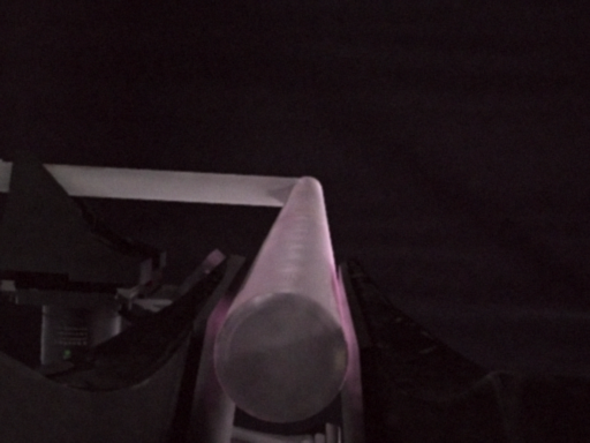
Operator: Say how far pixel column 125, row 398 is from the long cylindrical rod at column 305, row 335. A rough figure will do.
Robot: Around 4 cm.
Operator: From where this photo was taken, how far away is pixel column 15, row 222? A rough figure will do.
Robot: Around 38 cm.
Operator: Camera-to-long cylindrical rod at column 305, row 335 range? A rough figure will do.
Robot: Around 10 cm.
